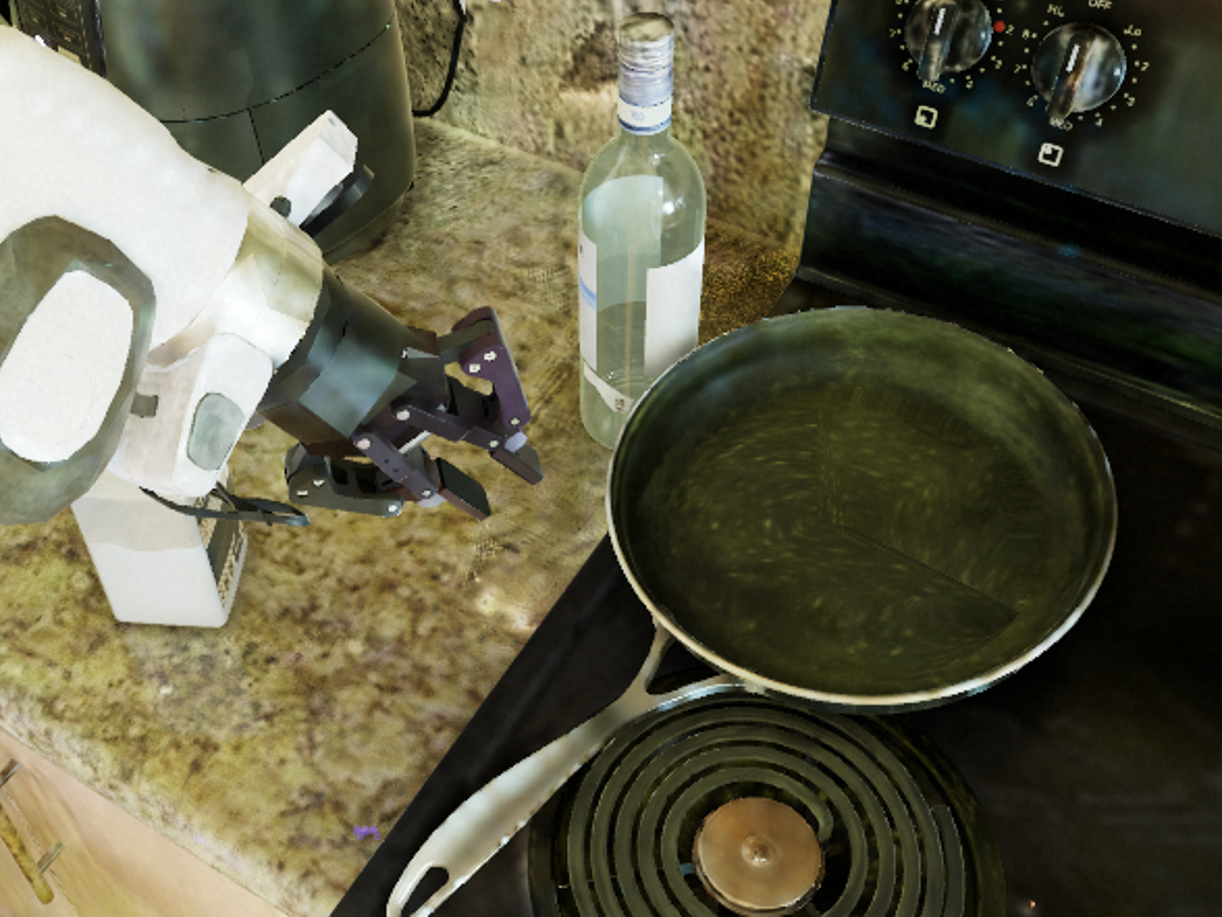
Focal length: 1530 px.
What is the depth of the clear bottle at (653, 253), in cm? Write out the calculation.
Physical size ≈ 7.5 cm
Endpoints: (577, 253), (704, 253)
Apparent size = 704 - 577 = 127 px
Distance from the camera = focal length × physical size / apparent size = 1530 × 7.5 / 127 = 90.4 cm
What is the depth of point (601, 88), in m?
1.150
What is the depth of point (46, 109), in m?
0.550
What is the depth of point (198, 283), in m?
0.599
